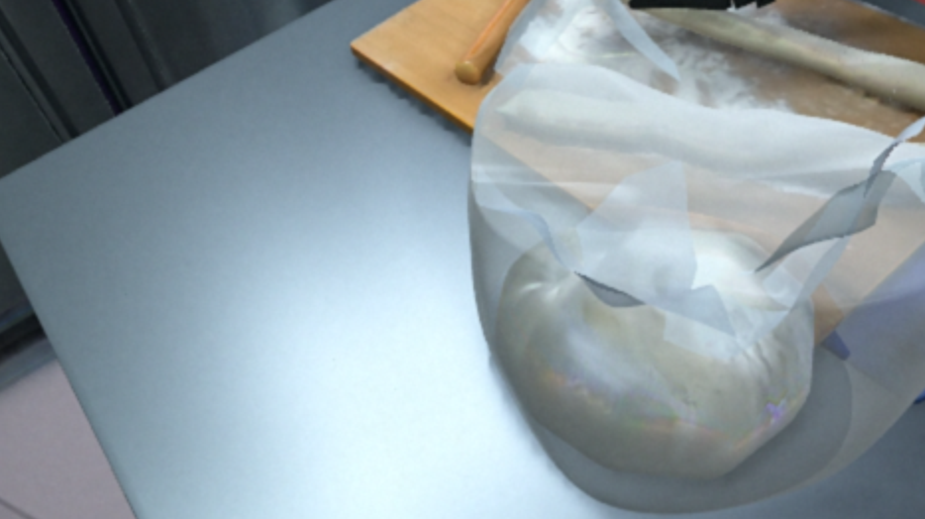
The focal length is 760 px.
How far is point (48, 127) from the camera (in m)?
1.345
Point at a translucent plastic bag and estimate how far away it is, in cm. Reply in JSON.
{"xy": [793, 333], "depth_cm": 36.6}
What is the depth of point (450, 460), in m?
0.511
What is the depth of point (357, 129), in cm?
70.8
